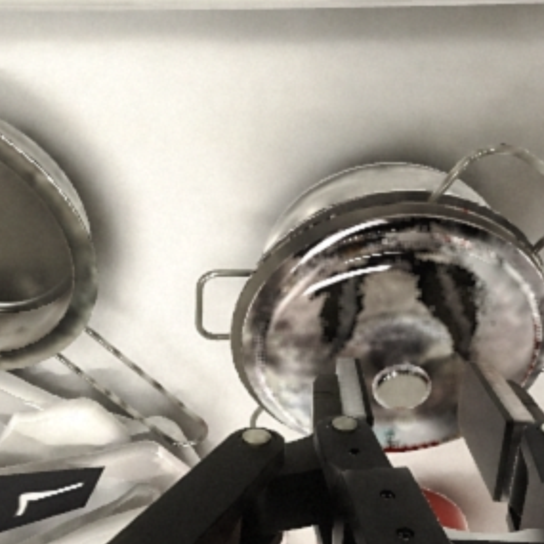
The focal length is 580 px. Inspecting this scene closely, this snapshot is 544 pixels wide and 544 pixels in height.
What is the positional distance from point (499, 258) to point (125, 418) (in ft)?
0.579

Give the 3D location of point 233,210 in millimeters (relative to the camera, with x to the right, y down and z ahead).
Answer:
(-13, -21, 208)

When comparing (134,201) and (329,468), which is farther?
(134,201)

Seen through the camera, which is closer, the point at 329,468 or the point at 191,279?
the point at 329,468

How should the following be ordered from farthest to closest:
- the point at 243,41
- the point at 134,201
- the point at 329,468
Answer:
the point at 134,201, the point at 243,41, the point at 329,468

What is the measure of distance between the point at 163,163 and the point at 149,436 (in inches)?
4.63

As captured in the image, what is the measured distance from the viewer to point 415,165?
0.190m

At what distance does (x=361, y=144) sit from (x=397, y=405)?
0.085m

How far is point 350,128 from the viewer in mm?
190

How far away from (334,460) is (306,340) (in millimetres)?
64

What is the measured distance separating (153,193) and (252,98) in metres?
0.048

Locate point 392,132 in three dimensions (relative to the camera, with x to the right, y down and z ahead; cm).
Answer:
(3.9, -4.4, 19.0)

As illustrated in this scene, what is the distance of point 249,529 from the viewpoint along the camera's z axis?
0.115m

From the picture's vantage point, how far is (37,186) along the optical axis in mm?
179

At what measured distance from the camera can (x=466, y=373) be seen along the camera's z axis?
6.28 inches

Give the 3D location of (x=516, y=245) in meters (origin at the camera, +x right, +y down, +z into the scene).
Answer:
(0.067, -0.007, 0.160)

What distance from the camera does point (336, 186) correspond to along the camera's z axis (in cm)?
18.5

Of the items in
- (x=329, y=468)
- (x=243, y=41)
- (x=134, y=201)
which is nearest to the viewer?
(x=329, y=468)

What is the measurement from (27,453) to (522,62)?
0.241 m

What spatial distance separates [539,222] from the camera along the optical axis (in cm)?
20.5

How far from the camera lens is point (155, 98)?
0.188 m

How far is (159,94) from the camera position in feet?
0.616
